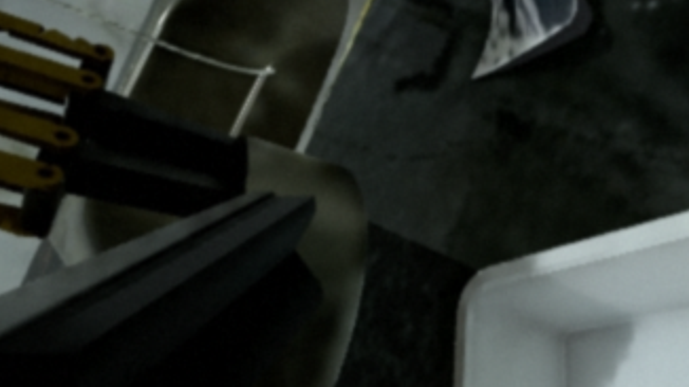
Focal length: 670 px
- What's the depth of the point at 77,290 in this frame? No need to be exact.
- About 8 cm.
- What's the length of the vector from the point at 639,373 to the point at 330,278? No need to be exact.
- Roughly 13 cm in a straight line.
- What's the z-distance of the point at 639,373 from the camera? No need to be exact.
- About 25 cm.
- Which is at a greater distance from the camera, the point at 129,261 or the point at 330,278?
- The point at 330,278, it's more distant.
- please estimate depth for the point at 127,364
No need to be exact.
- Looks like 7 cm.
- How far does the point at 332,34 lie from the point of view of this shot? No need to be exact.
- It's about 96 cm away.
